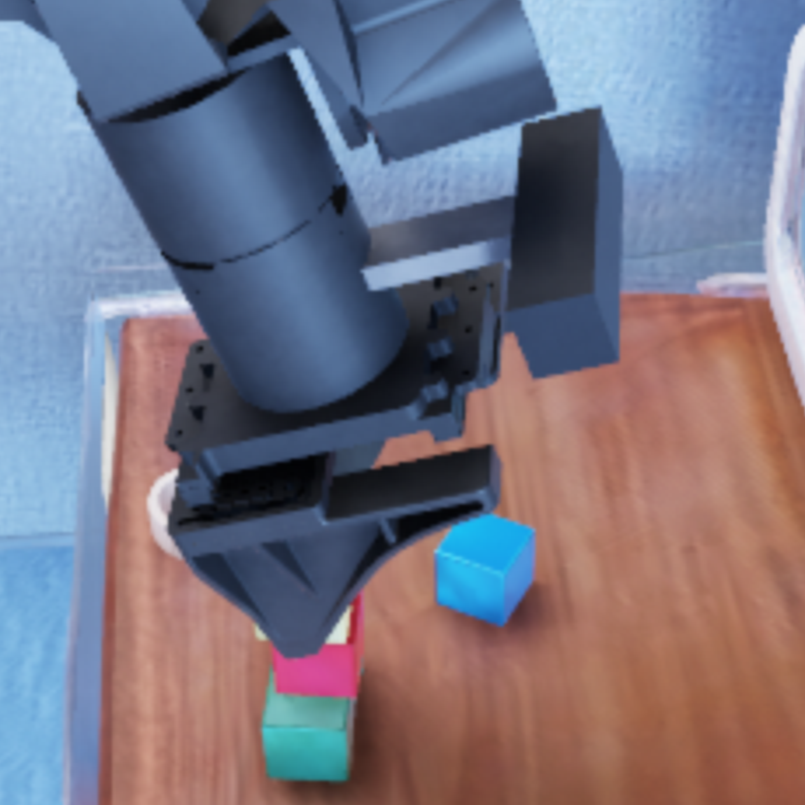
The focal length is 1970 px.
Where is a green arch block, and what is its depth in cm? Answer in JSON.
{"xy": [309, 750], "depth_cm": 69.9}
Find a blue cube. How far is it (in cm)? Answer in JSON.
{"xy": [495, 558], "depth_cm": 75.3}
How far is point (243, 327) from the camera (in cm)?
56.0
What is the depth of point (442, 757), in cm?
72.4
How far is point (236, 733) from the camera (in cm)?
72.6
